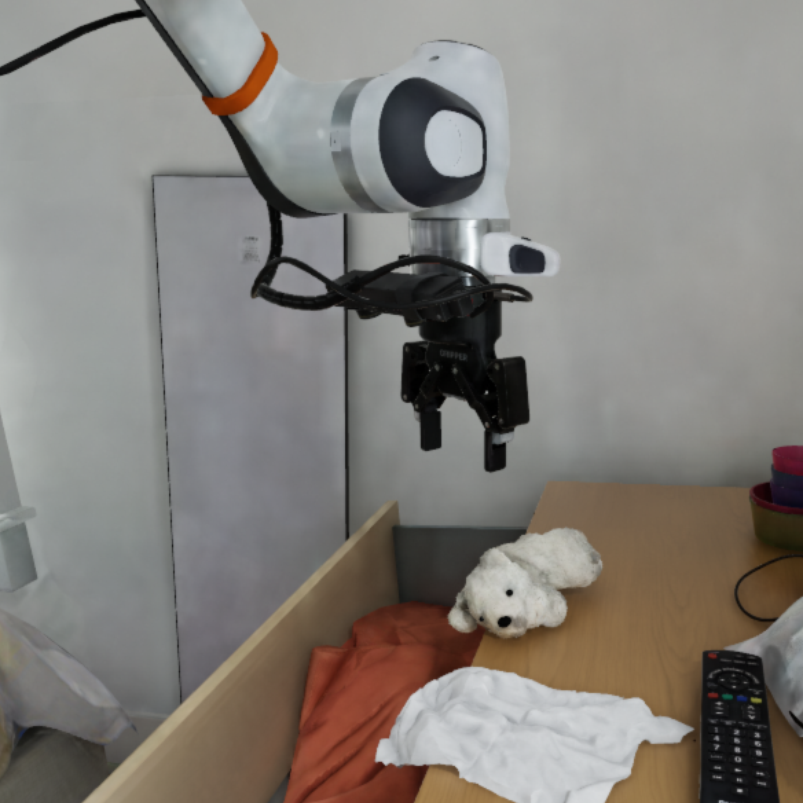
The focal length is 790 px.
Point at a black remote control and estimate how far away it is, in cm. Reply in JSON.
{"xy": [736, 695], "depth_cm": 61.4}
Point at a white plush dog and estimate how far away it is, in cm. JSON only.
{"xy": [528, 589], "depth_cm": 75.9}
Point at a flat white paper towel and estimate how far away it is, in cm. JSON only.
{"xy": [535, 732], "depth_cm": 59.2}
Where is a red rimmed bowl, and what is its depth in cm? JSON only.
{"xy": [791, 531], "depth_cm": 95.1}
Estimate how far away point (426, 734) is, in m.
0.591
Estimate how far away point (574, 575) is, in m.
0.817
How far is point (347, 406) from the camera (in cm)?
133.7
